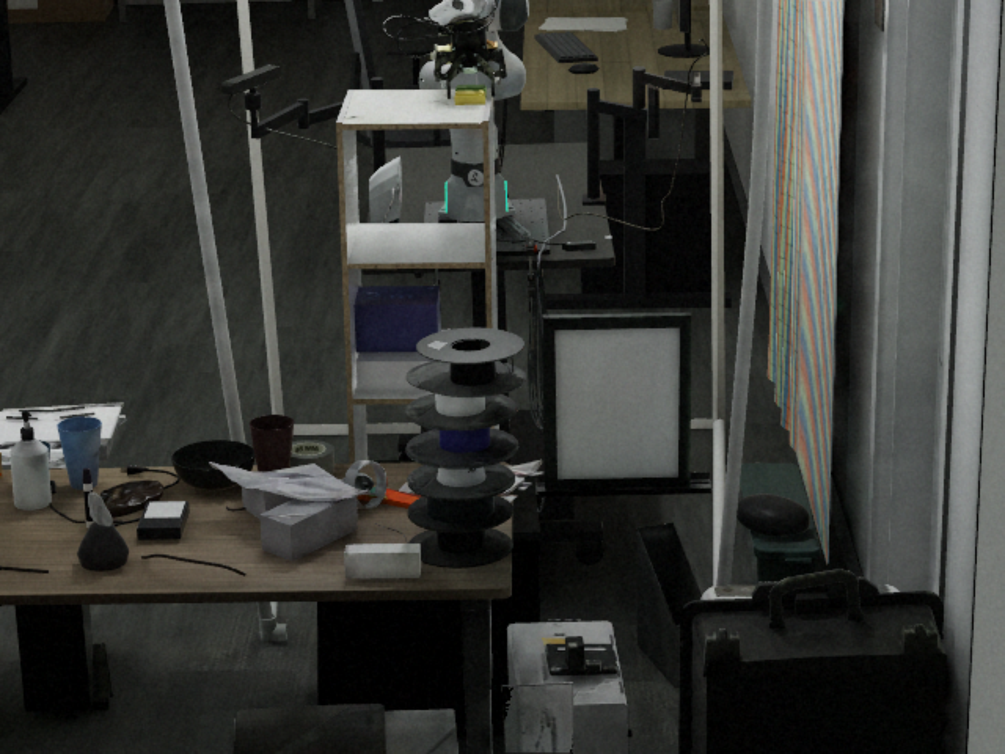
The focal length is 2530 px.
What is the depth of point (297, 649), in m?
6.056
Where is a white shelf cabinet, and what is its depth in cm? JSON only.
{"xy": [363, 106], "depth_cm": 529.4}
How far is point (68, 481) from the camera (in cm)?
515.3
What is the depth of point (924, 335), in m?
5.727
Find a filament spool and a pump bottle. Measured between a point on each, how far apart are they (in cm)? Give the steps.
Filament spool: at (459, 476), depth ≈ 470.6 cm
Pump bottle: at (27, 479), depth ≈ 498.3 cm
Gap in the image plane ≈ 85.5 cm
Depth gap = 498.3 - 470.6 = 27.7 cm
Total distance = √(gap in the image plane² + depth gap²) = √(85.5² + 27.7²) = 89.9 cm
